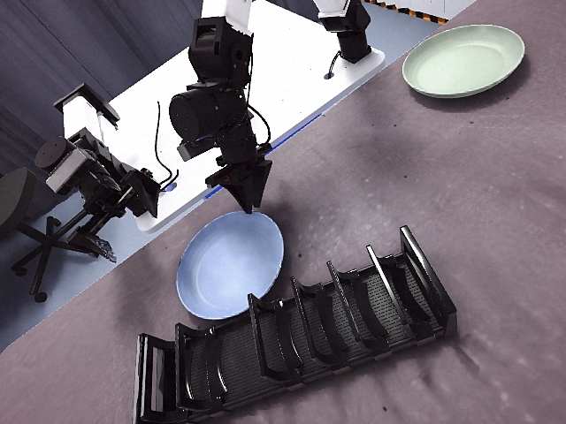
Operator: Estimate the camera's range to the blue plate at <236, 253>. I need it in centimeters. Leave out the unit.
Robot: 59.5
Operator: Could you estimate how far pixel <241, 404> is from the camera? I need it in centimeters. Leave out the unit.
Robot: 44.4
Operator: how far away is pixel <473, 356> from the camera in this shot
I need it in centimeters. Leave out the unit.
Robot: 38.6
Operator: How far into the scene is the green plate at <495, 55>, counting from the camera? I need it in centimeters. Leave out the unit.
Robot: 62.9
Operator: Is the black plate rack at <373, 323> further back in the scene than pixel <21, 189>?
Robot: Nope
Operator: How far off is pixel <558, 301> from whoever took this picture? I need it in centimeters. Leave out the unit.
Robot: 38.5
